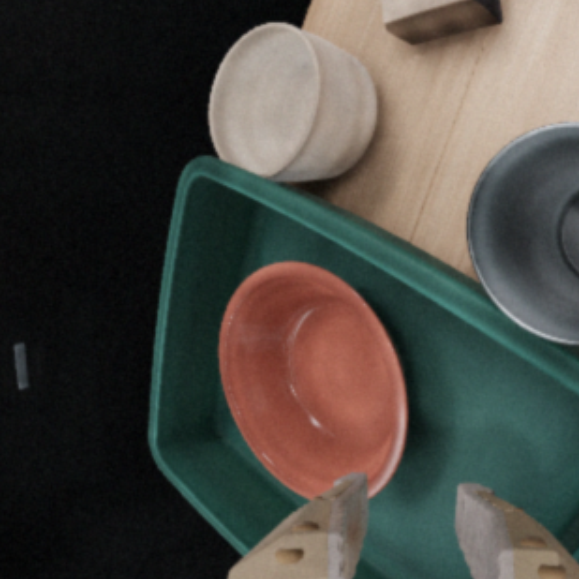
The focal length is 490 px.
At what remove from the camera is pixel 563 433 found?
0.235 m

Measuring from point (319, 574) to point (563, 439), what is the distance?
20.6 centimetres

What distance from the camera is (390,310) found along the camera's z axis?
1.016 feet

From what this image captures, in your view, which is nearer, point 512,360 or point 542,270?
point 542,270

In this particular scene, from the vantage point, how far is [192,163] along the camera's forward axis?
0.321 meters

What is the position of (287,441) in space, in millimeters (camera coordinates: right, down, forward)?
(-3, 111, 350)

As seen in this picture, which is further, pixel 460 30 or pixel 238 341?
pixel 238 341

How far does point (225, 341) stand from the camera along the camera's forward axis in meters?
0.355

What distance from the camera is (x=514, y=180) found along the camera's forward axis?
17.6cm

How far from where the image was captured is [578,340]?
0.484 ft

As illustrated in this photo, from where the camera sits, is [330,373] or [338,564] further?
[330,373]

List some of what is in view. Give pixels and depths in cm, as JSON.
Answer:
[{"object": "off-white cup", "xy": [300, 96], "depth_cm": 34.3}, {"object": "grey cup", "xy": [578, 192], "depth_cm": 21.7}, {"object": "orange bowl", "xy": [310, 341], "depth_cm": 35.7}]

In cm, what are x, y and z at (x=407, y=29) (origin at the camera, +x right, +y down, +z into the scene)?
(5.9, -15.3, 25.4)

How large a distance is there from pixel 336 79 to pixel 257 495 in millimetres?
331

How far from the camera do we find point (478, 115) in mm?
257

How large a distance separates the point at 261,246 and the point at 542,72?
0.238 metres

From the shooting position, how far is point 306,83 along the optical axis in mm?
338

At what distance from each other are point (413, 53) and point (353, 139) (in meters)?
0.070
